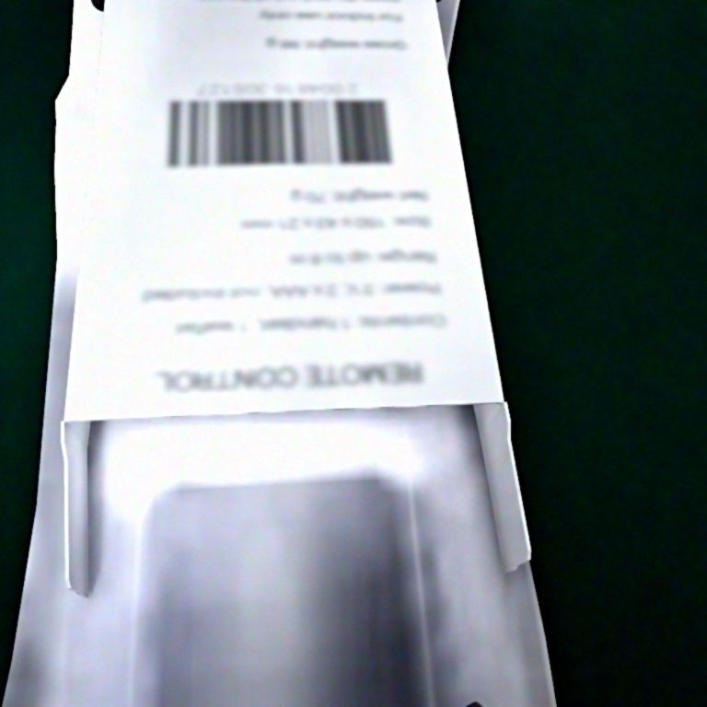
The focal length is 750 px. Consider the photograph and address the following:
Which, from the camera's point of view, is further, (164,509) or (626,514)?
(626,514)

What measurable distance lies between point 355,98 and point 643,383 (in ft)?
0.244

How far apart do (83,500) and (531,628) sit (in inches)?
2.60

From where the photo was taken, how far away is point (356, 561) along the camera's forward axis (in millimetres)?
100

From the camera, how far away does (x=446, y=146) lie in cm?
12.5

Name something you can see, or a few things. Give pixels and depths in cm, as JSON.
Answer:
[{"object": "white box", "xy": [316, 119], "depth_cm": 12.5}]

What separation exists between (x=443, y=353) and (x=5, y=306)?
0.276 ft

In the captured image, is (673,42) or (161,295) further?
(673,42)

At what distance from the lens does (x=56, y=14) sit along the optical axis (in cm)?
17.3

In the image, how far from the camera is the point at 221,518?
0.101 meters

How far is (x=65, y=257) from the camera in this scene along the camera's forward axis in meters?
0.126

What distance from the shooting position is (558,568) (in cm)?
12.5

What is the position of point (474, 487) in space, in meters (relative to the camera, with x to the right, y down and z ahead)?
(0.018, 0.020, 0.114)

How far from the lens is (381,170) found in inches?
4.78

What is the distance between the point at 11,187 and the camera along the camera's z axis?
151mm

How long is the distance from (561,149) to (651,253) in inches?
1.21

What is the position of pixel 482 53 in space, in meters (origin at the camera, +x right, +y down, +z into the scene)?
(0.030, -0.070, 0.176)

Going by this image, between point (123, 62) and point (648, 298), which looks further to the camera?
point (648, 298)
